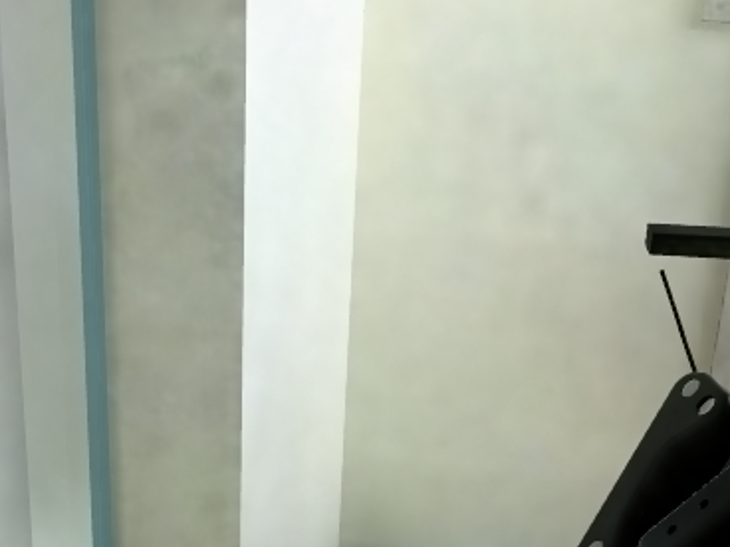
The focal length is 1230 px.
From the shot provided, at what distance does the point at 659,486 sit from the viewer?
0.302 m

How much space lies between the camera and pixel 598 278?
6.336 feet

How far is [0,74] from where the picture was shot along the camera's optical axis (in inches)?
42.13

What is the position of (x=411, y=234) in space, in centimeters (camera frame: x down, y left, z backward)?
(-6.2, -7.2, -194.3)

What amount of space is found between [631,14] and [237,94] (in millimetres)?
893

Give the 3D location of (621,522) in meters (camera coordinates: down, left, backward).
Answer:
(0.059, -0.061, -0.298)

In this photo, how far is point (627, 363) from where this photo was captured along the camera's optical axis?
6.504ft

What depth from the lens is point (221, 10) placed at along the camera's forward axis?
3.351ft

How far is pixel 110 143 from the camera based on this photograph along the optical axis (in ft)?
3.553

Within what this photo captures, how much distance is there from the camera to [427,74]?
1.836 m

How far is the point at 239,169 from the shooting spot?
42.39 inches

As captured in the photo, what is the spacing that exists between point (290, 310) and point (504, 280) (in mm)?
627

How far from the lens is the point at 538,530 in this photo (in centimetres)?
212.9

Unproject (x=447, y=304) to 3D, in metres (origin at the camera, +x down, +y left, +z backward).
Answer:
(0.048, -0.131, -1.983)
